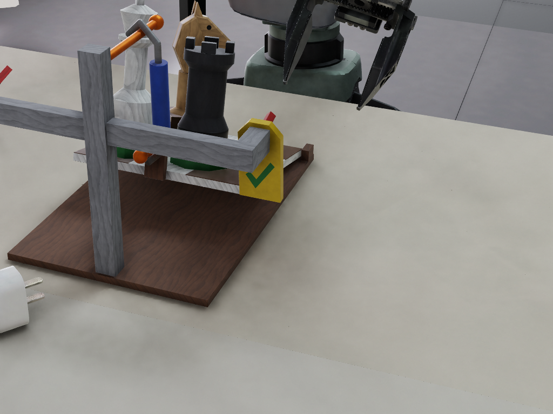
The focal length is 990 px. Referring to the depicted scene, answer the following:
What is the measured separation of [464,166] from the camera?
2.866 ft

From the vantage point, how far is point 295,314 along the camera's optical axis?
2.225ft

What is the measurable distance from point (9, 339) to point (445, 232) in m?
0.343

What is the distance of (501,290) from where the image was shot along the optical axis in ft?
2.330

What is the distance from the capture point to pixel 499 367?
2.081ft

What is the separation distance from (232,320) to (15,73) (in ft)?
1.583

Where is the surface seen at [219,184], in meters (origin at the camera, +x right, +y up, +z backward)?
(-0.043, 0.017, -0.738)

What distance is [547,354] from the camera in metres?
0.647

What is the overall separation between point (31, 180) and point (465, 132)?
15.81 inches

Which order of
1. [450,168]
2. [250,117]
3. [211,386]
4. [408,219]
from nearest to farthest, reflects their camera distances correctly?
[211,386]
[408,219]
[450,168]
[250,117]

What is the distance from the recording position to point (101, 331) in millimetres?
656

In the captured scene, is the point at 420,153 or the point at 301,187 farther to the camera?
the point at 420,153

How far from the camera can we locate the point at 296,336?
2.156 feet

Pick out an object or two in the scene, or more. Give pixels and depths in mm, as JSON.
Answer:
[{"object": "rook", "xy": [204, 106], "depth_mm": 752}, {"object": "hook", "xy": [161, 112], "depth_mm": 701}, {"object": "tilted chessboard stand", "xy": [211, 229], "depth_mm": 759}]

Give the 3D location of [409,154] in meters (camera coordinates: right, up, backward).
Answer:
(0.120, 0.048, -0.891)

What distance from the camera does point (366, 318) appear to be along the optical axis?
67.7cm

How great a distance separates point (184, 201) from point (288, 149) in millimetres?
114

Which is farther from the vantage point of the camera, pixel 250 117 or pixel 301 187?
pixel 250 117
